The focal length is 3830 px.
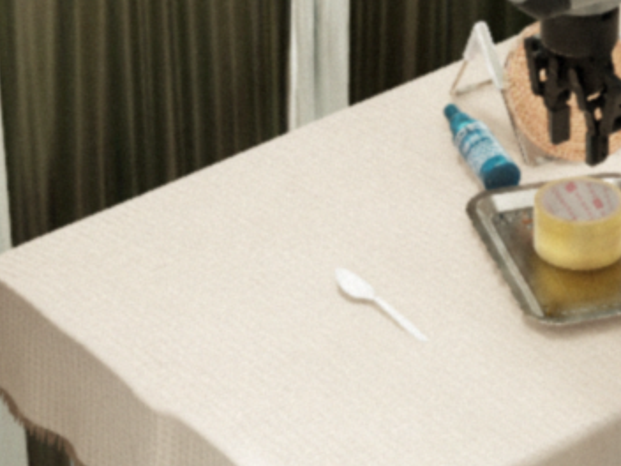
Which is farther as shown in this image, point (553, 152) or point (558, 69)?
point (553, 152)

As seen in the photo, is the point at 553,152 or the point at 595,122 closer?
the point at 595,122

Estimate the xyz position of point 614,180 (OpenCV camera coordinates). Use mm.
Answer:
(310, -53, 3902)

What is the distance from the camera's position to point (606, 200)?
3.823m

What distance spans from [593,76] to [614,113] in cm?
4.0

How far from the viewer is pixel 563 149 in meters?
3.952

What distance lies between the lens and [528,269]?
3.786 m

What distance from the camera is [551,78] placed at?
3.629 m

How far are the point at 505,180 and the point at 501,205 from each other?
0.114 feet

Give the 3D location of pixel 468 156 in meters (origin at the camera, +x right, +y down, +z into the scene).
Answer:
(0.162, -0.079, 3.929)

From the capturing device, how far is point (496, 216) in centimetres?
387.0

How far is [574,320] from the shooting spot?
12.080 feet

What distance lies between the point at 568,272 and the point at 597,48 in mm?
300

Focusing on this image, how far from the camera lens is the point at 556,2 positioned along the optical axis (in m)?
3.391

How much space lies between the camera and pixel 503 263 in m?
3.768

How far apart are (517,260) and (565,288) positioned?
0.069m
